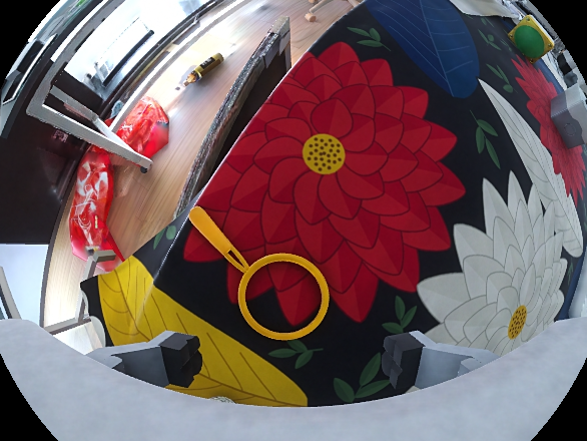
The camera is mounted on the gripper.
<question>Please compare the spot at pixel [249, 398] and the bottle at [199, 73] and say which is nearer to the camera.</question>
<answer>spot at pixel [249, 398]</answer>
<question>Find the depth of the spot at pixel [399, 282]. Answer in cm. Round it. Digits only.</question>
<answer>14</answer>
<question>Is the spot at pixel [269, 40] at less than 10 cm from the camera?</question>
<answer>no</answer>
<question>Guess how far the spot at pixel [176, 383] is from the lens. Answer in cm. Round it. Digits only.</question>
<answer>6</answer>
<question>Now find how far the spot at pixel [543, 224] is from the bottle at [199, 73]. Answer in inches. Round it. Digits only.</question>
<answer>52</answer>
